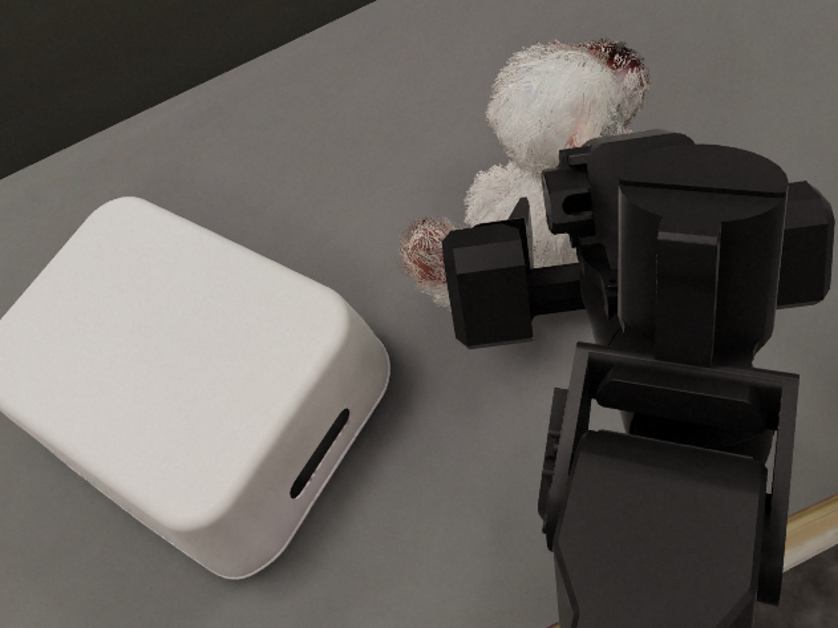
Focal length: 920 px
- For a 14 cm opening, is the white container seen at (186, 316) narrow enough? True or false?
- False
- Looking at this photo, what's the depth of the white container seen at (186, 316)? (in cm)
- The depth is 67.1 cm.
